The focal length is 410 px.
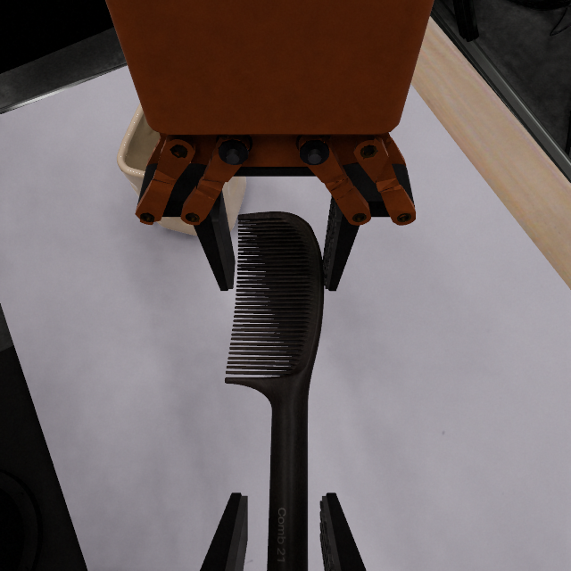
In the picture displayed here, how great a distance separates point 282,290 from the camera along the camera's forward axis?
239 mm

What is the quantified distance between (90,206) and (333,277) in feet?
1.06

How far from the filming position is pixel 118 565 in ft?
1.10

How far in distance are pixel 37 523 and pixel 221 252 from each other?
554 millimetres

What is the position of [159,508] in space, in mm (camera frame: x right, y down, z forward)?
(-106, 188, 350)

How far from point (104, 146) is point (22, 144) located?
90mm

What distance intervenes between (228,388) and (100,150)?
297 mm

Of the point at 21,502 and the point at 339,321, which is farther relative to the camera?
the point at 21,502

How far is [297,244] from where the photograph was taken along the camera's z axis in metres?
0.25

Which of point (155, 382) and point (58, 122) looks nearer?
point (155, 382)

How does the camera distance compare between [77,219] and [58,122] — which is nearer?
[77,219]

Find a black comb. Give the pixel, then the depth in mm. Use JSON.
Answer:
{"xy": [302, 309], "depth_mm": 236}

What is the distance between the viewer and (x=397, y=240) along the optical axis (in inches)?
16.76

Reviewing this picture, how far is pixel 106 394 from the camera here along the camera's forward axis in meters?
0.38

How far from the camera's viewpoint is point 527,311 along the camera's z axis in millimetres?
402

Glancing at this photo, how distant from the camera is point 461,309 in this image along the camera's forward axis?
1.321 ft

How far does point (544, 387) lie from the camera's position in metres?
0.38

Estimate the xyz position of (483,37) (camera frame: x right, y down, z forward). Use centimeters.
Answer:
(63.5, -79.5, 133.2)
